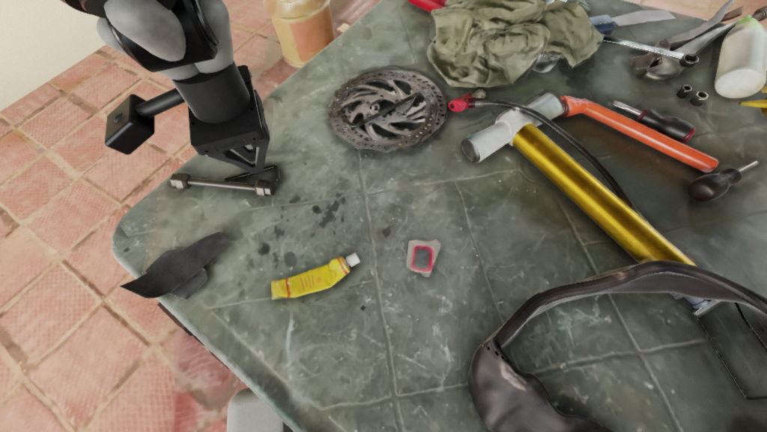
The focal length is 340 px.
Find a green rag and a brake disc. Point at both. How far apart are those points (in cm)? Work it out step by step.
Green rag: pixel (486, 52), depth ≈ 50.5 cm
Brake disc: pixel (362, 108), depth ≈ 48.4 cm
Difference across the image ≈ 20.2 cm
Depth difference = 50.5 - 48.4 = 2.1 cm
Total distance = sqrt(difference across the image^2 + depth difference^2) = sqrt(20.2^2 + 2.1^2) = 20.3 cm
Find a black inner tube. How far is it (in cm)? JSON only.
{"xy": [523, 406], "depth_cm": 27.6}
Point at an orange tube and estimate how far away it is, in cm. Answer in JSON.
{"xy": [692, 154], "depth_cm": 40.0}
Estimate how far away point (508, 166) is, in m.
0.43
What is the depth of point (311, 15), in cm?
145.1
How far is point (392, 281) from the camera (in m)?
0.36
